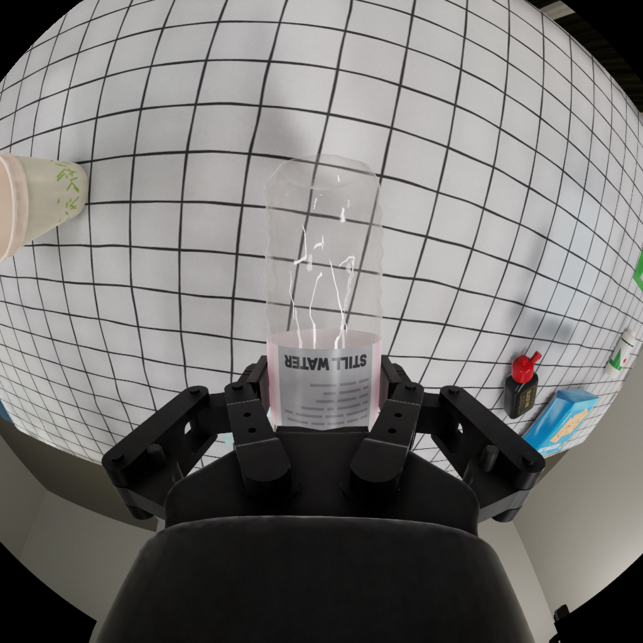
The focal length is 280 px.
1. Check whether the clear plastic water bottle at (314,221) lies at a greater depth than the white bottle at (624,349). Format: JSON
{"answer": false}
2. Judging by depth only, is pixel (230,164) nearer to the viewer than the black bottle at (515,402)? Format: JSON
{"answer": true}
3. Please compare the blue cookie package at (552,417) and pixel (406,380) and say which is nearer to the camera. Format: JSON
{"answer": "pixel (406,380)"}
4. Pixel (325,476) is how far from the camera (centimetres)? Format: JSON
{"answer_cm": 6.5}
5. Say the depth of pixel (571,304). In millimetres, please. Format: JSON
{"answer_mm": 249}
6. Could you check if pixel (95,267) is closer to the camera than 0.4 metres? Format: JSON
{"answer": true}
